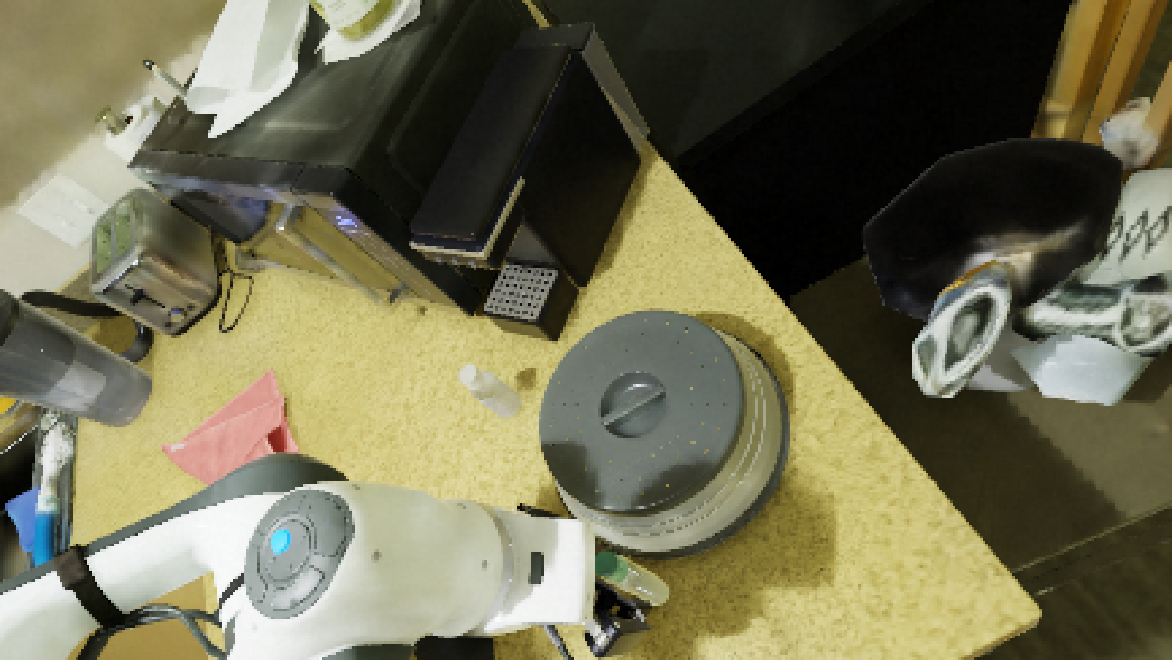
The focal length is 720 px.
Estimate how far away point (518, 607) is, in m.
0.455
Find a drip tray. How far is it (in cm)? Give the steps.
Pixel: (523, 298)
Endpoints: (495, 284), (569, 316)
Size in the image = √((569 − 495)² + (316 − 284)²) = 81 px
Physical size ≈ 10.2 cm
Depth = focal length × physical size / size in the image = 720 × 10.2 / 81 = 90.7 cm
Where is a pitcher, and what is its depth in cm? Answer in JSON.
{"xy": [36, 369], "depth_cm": 112.7}
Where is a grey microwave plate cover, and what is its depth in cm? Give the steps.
Pixel: (618, 396)
Endpoints: (549, 380), (773, 492)
Size in the image = √((773 − 549)² + (492 − 380)²) = 250 px
Physical size ≈ 24.8 cm
Depth = focal length × physical size / size in the image = 720 × 24.8 / 250 = 71.4 cm
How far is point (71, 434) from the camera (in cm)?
132.1
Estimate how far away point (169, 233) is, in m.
1.280
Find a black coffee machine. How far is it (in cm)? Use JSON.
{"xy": [567, 128], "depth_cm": 81.4}
